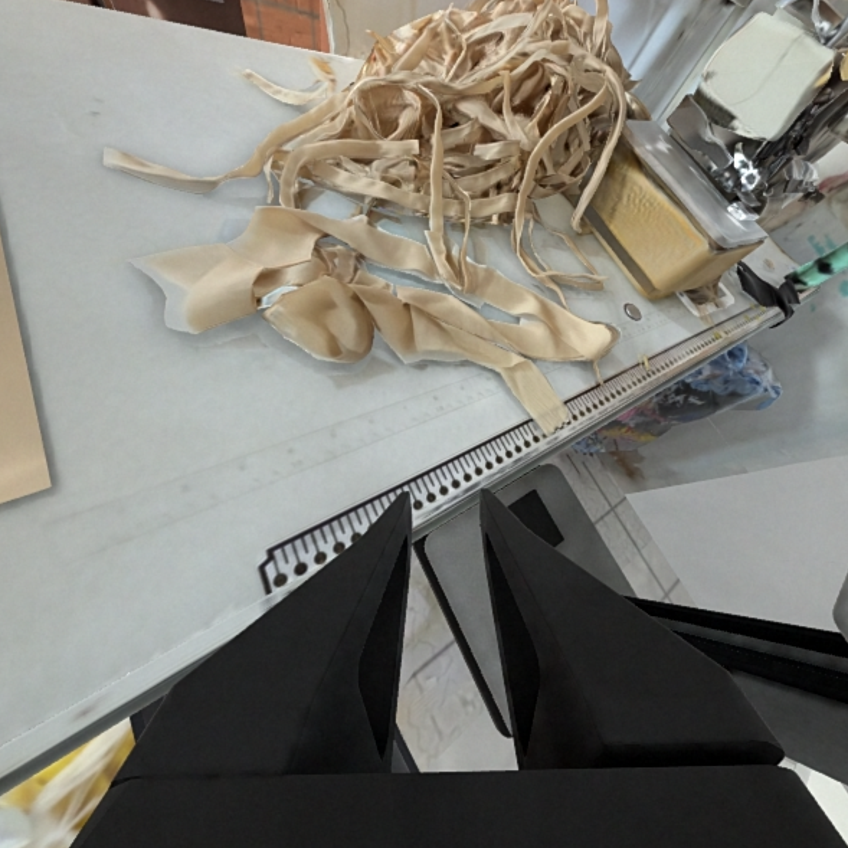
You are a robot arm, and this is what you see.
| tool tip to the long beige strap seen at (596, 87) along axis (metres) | 0.289 |
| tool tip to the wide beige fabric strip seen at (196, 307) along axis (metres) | 0.096 |
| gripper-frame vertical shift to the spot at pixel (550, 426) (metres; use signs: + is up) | -0.037 |
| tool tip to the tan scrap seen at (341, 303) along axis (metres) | 0.122 |
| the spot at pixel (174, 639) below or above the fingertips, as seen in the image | below |
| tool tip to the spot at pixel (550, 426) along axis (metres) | 0.127 |
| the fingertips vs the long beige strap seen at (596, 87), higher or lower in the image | lower |
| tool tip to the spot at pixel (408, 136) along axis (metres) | 0.295 |
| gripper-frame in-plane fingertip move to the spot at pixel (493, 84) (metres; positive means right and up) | 0.049, 0.234 |
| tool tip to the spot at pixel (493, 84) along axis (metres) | 0.302 |
